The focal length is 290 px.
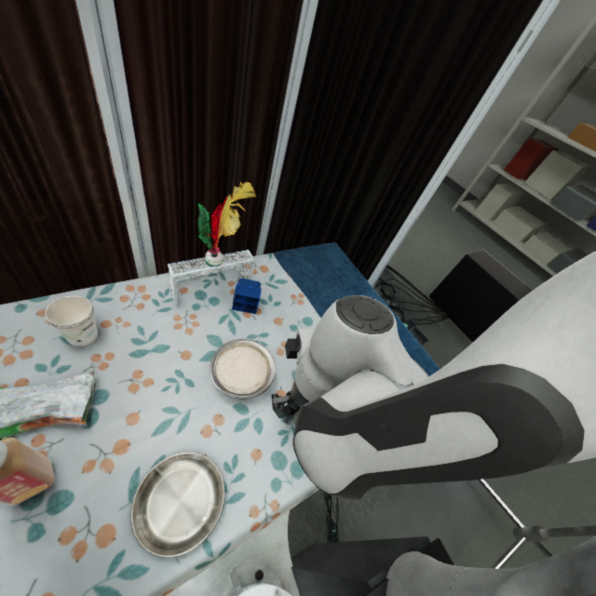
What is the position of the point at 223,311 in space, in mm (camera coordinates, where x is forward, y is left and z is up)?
(735, 188, -34)

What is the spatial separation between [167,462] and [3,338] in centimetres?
40.9

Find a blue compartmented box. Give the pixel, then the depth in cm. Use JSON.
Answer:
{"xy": [247, 295], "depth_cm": 70.5}

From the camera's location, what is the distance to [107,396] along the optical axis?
0.55 m

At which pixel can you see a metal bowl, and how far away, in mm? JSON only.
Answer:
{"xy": [260, 347], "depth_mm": 652}

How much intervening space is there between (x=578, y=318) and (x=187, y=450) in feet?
1.87

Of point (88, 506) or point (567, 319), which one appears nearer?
point (567, 319)

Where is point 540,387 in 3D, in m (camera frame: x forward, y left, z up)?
(0.151, -0.126, -0.047)

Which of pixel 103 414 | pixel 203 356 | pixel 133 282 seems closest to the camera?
pixel 103 414

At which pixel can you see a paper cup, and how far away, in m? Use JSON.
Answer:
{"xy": [73, 317], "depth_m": 0.595}

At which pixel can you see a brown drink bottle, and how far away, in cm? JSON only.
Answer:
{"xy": [32, 471], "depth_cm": 39.1}

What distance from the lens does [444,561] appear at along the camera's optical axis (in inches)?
20.03

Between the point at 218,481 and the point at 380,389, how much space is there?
36.4 cm

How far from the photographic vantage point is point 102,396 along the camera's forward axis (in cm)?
54.6

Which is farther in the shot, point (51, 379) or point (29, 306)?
point (29, 306)

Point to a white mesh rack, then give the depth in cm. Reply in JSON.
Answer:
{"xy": [208, 268], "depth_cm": 65.3}

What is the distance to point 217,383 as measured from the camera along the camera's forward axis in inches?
22.69

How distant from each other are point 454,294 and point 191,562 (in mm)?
1996

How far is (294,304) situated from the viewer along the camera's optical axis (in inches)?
31.69

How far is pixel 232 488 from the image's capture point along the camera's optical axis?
1.656ft

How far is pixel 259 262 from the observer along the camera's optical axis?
0.88 metres

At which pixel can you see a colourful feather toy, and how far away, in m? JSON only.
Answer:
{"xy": [230, 220], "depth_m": 0.589}

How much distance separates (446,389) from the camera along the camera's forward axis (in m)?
0.18
